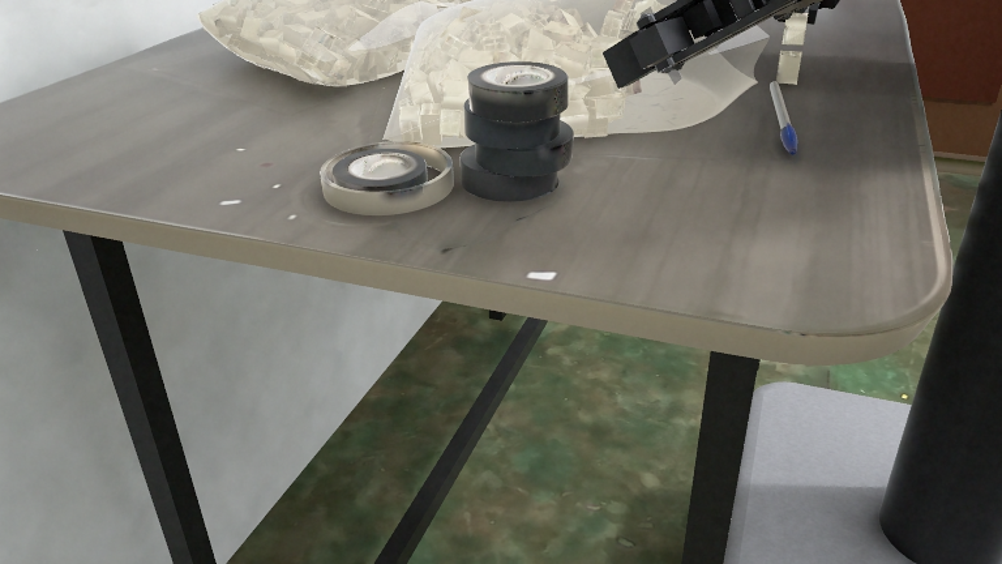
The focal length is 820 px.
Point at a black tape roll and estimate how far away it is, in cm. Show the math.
Location: (346, 174)
Edges: (333, 170), (426, 170)
Size in pixels = 426 − 333 = 93 px
Actual size ≈ 5.9 cm
Distance = focal length × actual size ÷ size in pixels = 820 × 5.9 ÷ 93 = 52.0 cm
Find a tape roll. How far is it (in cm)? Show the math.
Location: (441, 186)
Edges: (322, 185), (452, 171)
Size in pixels = √((452 − 322)² + (185 − 171)²) = 131 px
Actual size ≈ 8.1 cm
Distance = focal length × actual size ÷ size in pixels = 820 × 8.1 ÷ 131 = 50.7 cm
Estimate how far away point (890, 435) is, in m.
1.063
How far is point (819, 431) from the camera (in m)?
1.072
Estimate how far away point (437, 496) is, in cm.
110.3
